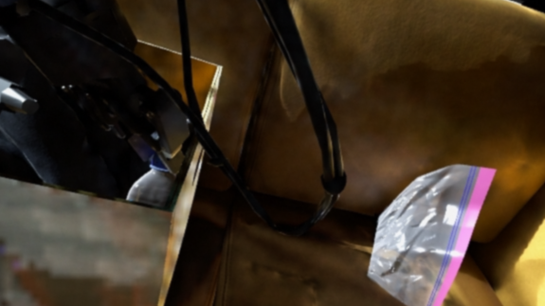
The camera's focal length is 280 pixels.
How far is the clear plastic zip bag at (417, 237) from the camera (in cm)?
48.2
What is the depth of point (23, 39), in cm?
17.8
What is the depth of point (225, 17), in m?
0.45
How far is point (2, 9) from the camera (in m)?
0.16
